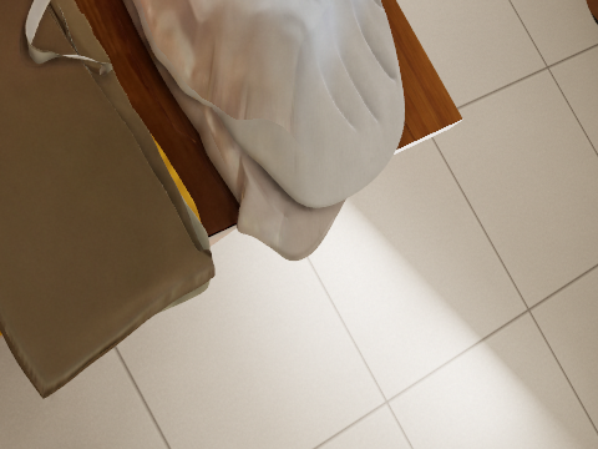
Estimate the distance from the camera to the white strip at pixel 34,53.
4.0 feet, roughly.
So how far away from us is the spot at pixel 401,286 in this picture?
That's 8.1 feet.
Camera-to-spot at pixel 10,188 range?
3.8 feet.
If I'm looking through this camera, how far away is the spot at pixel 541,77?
Estimated at 9.5 feet.
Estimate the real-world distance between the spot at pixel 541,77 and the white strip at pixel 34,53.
~6.2 feet
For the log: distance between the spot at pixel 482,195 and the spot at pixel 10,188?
About 5.4 feet, straight-line.
